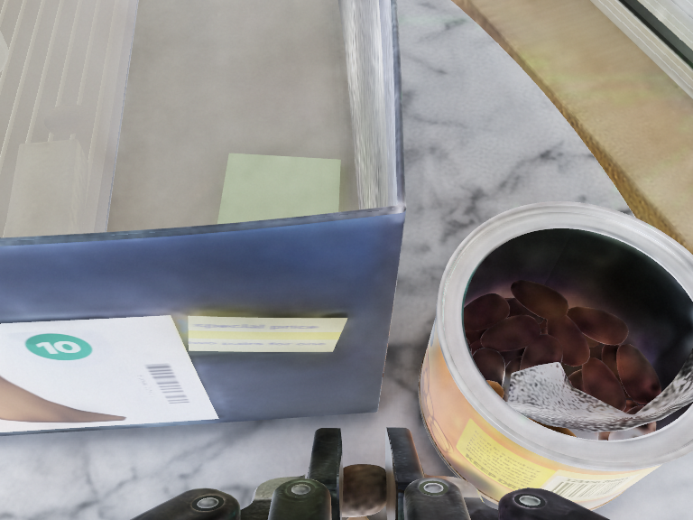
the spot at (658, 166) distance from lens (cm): 34.1
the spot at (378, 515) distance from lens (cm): 21.8
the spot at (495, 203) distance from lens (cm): 29.0
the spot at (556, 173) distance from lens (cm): 30.0
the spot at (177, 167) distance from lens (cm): 29.5
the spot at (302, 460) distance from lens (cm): 22.8
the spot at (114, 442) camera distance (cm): 23.0
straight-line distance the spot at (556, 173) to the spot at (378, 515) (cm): 17.1
